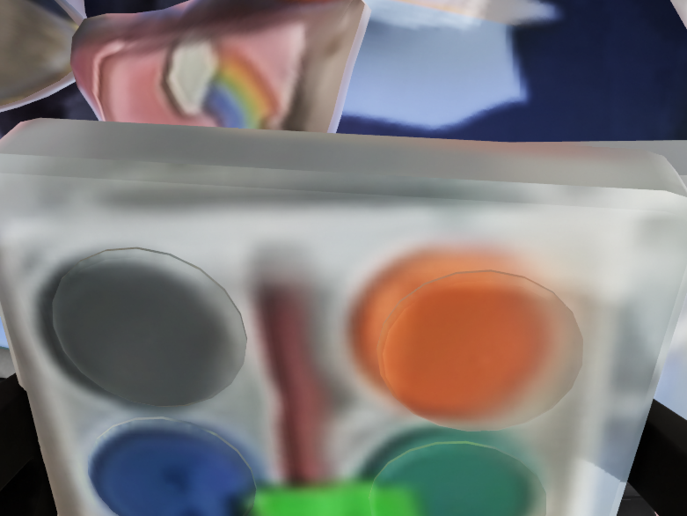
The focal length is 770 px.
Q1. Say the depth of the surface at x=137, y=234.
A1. About 83 millimeters from the camera.

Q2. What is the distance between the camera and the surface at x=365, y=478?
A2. The surface at x=365, y=478 sits about 100 millimeters away.

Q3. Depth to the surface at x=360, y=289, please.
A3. 84 millimeters or so.

